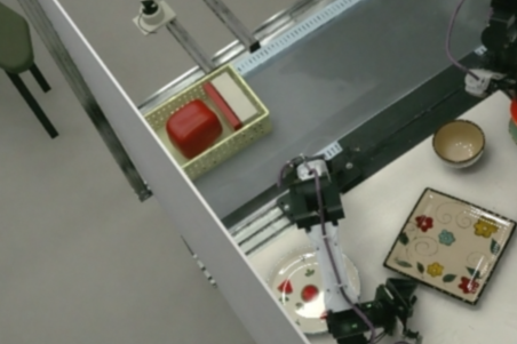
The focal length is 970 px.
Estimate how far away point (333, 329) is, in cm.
183.1
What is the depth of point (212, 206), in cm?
225.7
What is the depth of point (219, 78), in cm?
234.5
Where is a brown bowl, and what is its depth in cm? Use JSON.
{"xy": [461, 141], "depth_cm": 217.9}
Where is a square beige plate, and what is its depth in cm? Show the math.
Position in the image: (479, 237)
Opposite edges: (404, 221), (496, 267)
Size in pixels = sqrt((496 - 404)**2 + (267 - 221)**2) = 103 px
True size ~ 21.7 cm
Depth = focal length * true size / size in pixels = 970 * 21.7 / 103 = 204.4 cm
